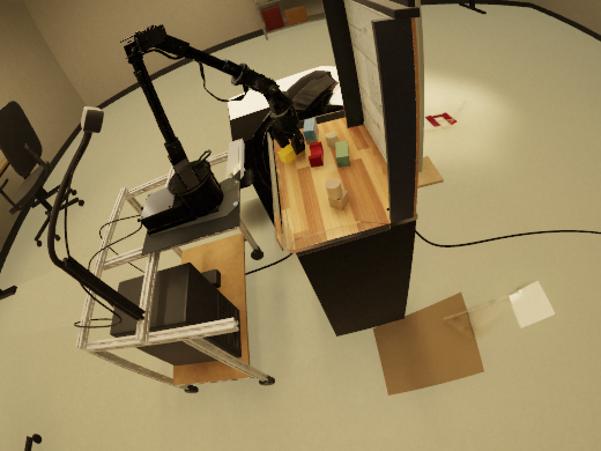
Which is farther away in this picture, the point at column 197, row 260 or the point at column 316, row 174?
point at column 197, row 260

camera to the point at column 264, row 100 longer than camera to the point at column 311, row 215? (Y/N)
Y

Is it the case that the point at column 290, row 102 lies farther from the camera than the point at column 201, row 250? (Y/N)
N

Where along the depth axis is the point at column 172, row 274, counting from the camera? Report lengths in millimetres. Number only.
677

